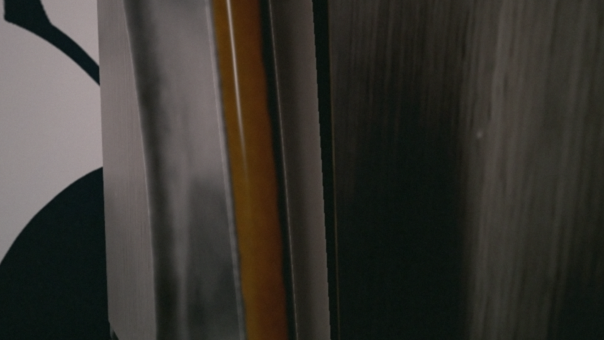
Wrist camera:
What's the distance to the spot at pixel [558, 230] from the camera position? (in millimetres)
Its depth is about 126 mm.
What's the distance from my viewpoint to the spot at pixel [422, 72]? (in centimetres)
Maybe 15.4 cm.
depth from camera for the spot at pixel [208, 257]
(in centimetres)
I'd estimate 18.3 cm.
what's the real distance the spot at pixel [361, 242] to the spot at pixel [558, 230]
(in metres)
The distance is about 0.067 m.
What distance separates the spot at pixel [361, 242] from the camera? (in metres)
It's about 0.185 m away.
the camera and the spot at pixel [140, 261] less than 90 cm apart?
Yes.
